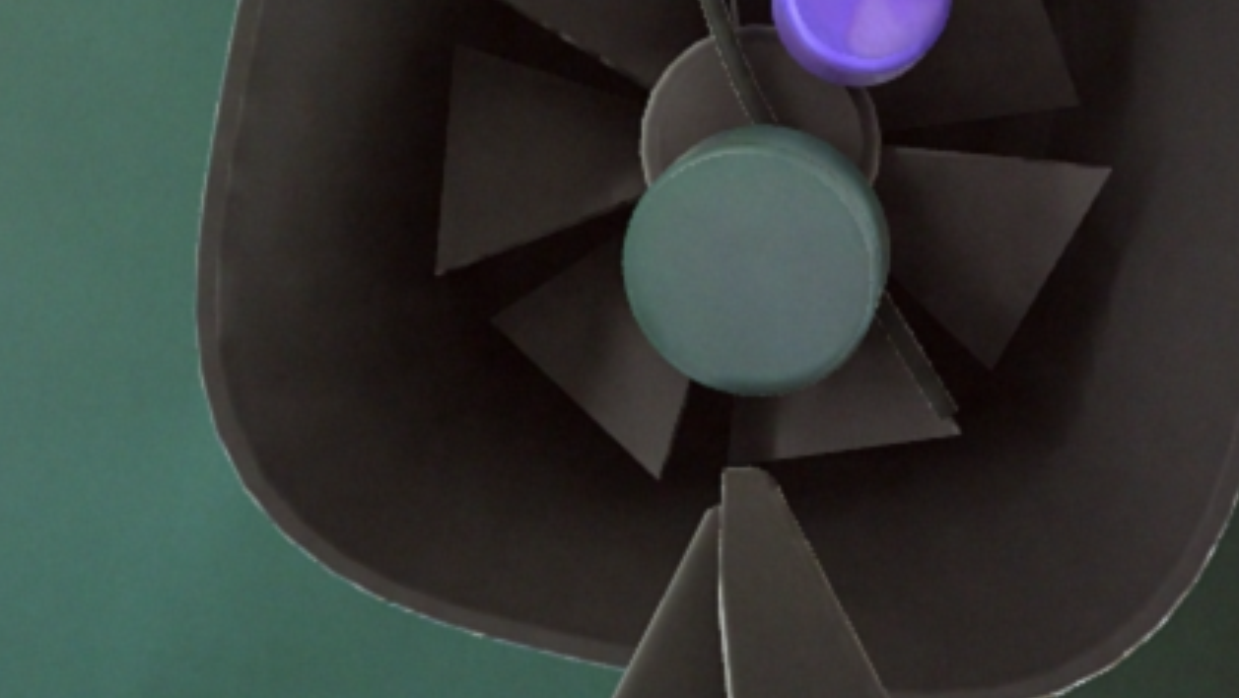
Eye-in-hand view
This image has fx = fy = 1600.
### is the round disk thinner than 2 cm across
No.

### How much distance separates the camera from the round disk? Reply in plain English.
That's 23.2 cm.

